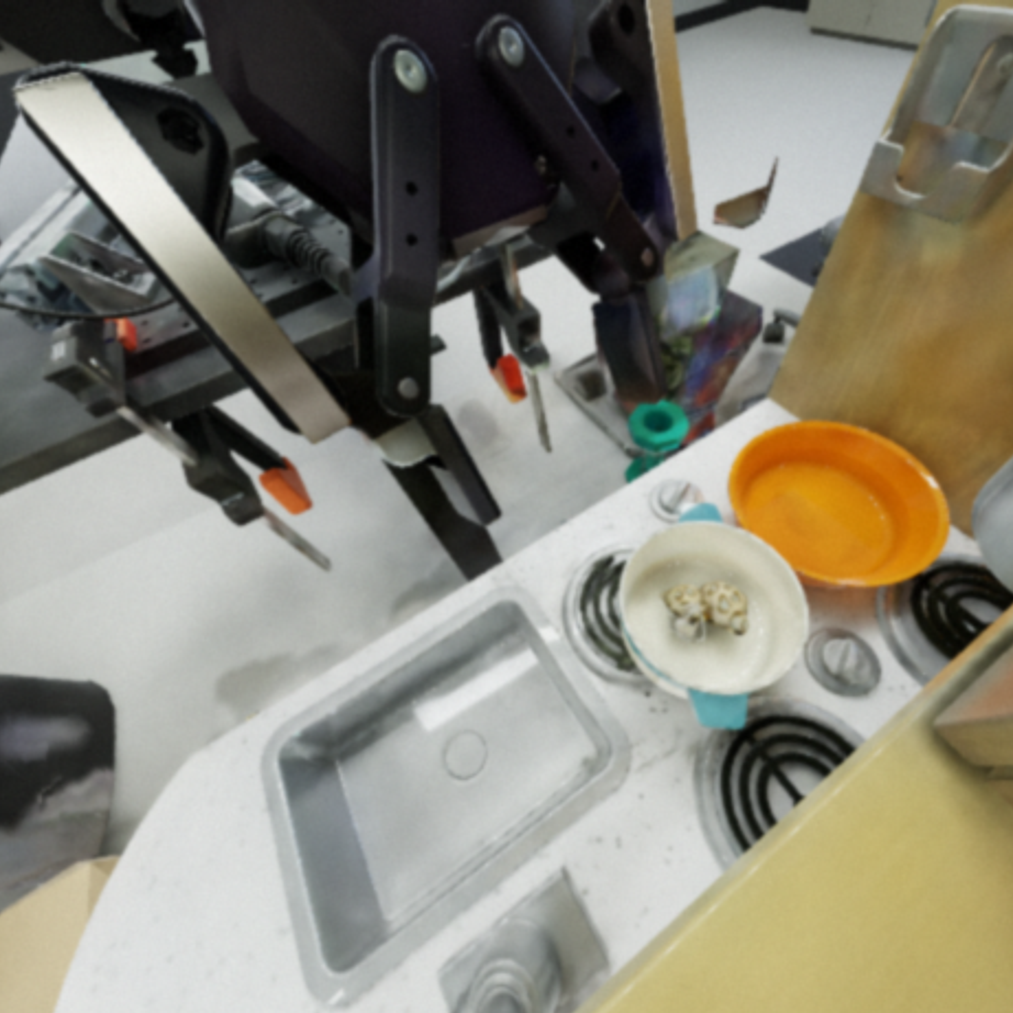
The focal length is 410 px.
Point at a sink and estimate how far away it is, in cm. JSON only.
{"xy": [420, 770], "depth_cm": 37.5}
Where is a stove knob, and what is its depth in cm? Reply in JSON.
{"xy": [855, 664], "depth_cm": 30.5}
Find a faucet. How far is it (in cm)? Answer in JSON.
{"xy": [539, 928], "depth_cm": 24.3}
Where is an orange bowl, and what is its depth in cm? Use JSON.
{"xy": [809, 493], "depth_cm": 38.1}
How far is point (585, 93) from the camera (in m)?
0.118
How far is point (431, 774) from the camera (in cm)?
37.2
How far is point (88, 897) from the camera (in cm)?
62.0
